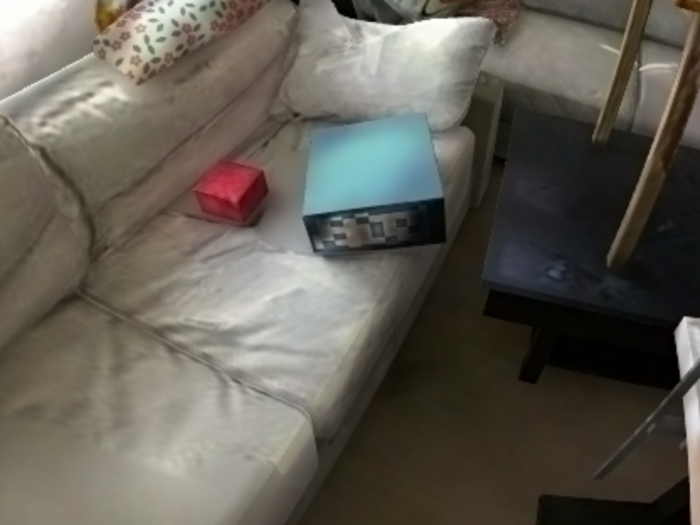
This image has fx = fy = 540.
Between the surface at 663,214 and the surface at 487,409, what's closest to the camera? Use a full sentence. In the comparison between the surface at 663,214 and the surface at 487,409, the closer to the camera is the surface at 663,214.
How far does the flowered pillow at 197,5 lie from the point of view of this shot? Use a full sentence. Looking through the camera, the flowered pillow at 197,5 is about 1.147 metres away.
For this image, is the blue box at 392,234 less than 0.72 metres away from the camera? No
